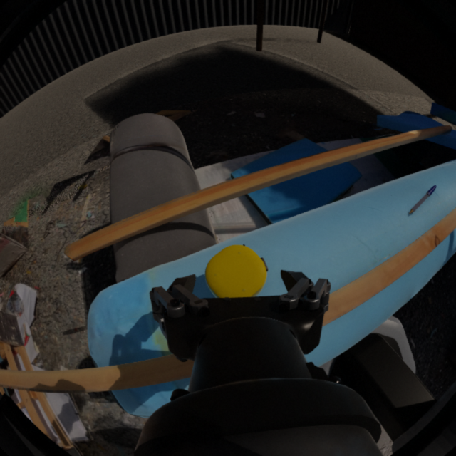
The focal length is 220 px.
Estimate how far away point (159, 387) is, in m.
0.202
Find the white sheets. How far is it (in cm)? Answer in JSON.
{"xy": [28, 295], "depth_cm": 91.8}
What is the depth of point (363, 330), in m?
0.236
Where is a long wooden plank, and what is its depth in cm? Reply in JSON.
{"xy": [139, 378], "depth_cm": 17.7}
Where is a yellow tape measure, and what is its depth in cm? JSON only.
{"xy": [245, 279], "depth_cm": 21.1}
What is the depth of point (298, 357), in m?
0.064
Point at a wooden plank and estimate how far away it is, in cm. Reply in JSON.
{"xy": [333, 159], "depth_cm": 49.6}
